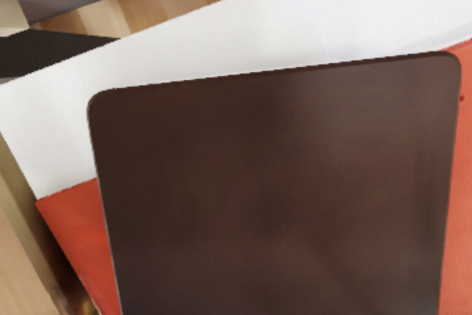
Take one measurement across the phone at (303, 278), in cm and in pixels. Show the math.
Physical size ≈ 7.6 cm
Opposite edges: (115, 278), (441, 278)
Size in pixels = 441 - 115 = 326 px
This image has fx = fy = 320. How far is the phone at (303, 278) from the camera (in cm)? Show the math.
Distance = focal length · physical size / size in pixels = 320 · 7.6 / 326 = 7.5 cm
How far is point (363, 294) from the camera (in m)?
0.08
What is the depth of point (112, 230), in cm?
7.2
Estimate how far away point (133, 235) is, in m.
0.07
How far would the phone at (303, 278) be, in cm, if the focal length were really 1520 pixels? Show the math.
Distance = focal length · physical size / size in pixels = 1520 · 7.6 / 326 = 35.4 cm
